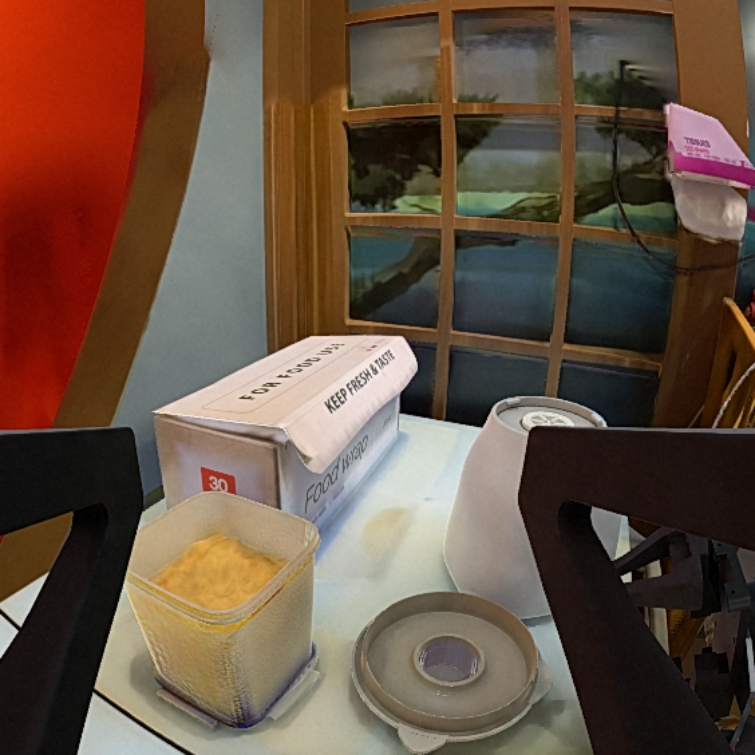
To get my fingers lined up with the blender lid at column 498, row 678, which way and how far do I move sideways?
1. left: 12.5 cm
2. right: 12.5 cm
2

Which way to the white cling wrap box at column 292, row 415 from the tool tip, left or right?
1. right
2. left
2

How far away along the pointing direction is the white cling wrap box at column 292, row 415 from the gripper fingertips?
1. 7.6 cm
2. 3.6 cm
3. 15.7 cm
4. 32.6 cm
4

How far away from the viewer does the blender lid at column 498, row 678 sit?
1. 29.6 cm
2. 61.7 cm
1

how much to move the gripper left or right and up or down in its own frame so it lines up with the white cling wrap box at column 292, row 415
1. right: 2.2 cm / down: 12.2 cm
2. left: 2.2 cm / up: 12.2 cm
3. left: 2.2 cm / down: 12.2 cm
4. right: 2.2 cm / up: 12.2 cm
3

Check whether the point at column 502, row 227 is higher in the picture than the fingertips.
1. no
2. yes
2

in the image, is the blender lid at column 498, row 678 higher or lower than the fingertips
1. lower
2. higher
1

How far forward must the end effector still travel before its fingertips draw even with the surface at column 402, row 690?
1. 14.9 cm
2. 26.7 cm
1

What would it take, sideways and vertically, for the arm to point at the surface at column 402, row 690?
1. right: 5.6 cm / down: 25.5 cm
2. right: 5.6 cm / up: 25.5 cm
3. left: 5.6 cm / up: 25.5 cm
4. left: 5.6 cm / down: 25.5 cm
1

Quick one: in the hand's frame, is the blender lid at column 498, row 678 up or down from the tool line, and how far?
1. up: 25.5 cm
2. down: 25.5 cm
2

